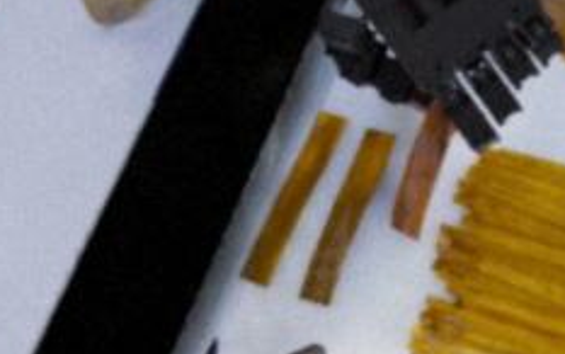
Assess if point (333, 1) is at a larger distance from the camera than point (362, 209). Return a boolean.
false

Looking at this photo, what's the depth of point (391, 195)? Answer in a sentence.
The distance between the lens and point (391, 195) is 1.31 metres.

What depth would a depth sensor at the camera report for the golden-brown strips @ (474, 352)? Answer in a sentence.
The golden-brown strips @ (474, 352) have a depth from the camera of 1.26 metres.

In this picture, how far from the camera is the reddish-brown fabric strip @ (408, 212)? Answer in a sentence.
The scene depth at the reddish-brown fabric strip @ (408, 212) is 1.25 metres.

Between point (270, 282) and the reddish-brown fabric strip @ (408, 212), how far is it? Answer in a sentence.
Between the reddish-brown fabric strip @ (408, 212) and point (270, 282), the distance is 0.16 metres.

What is the depth value of point (541, 345)? Answer in a sentence.
The z-distance from the camera to point (541, 345) is 1.26 metres.

How far into the scene is point (304, 207), counting from the camera? Answer in a sentence.
Point (304, 207) appears at a camera distance of 1.30 metres.

Depth of point (270, 282) from the viewer? Answer in a sentence.
The range from the camera to point (270, 282) is 1.28 metres.

